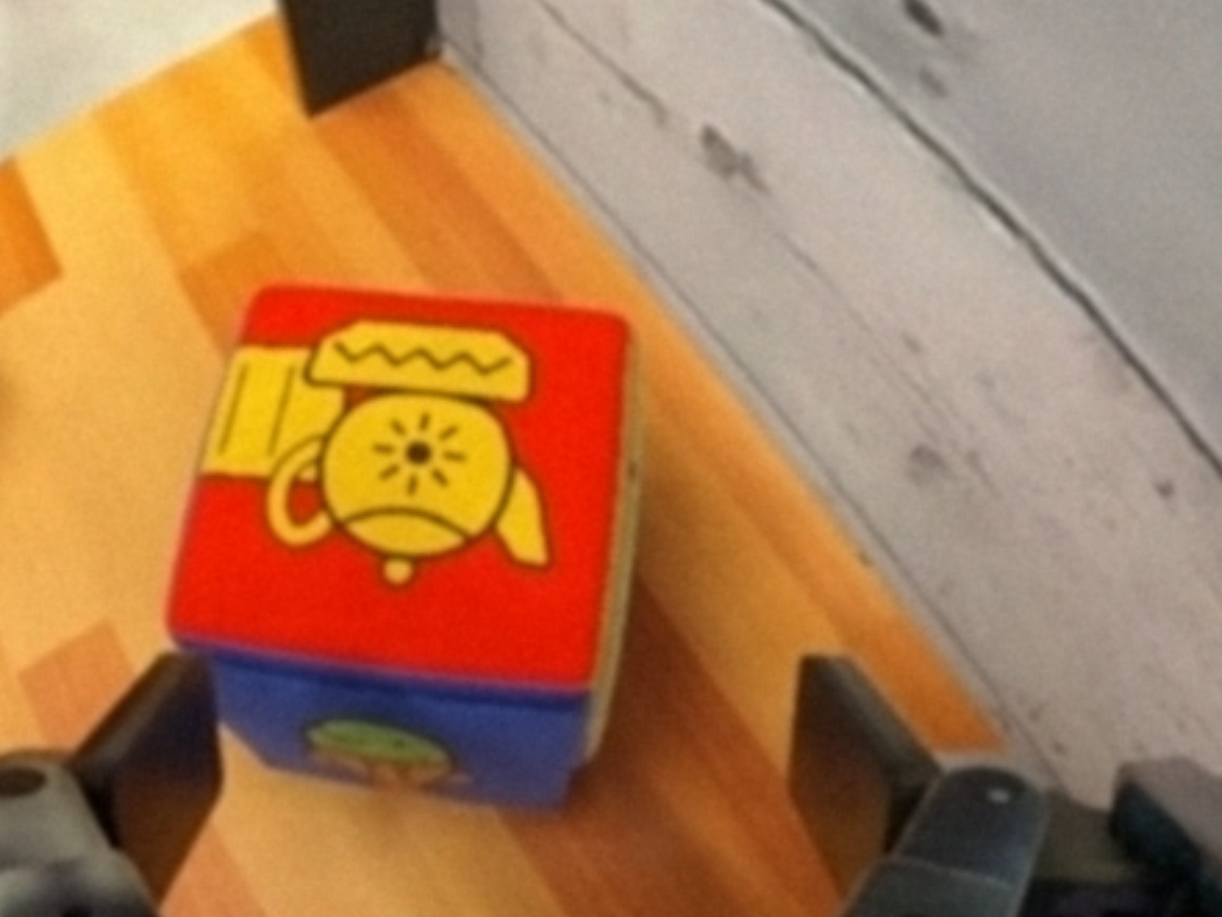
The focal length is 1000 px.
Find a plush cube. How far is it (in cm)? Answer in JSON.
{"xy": [370, 487], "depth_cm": 17.0}
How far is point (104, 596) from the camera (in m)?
0.246
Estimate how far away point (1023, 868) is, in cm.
7.1
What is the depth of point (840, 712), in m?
0.109
